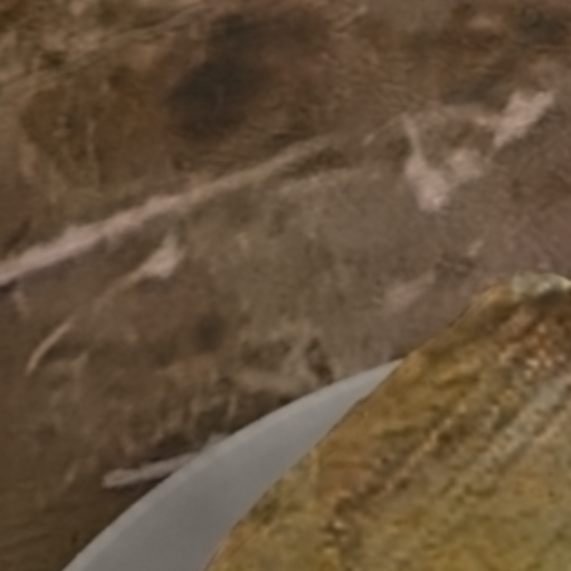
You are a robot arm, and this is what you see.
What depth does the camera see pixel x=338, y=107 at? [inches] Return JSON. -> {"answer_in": 14.0}
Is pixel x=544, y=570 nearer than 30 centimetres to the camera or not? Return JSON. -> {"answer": true}
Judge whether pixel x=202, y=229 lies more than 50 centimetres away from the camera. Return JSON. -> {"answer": false}
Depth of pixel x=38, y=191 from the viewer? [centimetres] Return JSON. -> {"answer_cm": 34.2}
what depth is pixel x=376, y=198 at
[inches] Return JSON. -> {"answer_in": 13.3}
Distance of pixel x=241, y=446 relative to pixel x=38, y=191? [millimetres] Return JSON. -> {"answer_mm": 107}
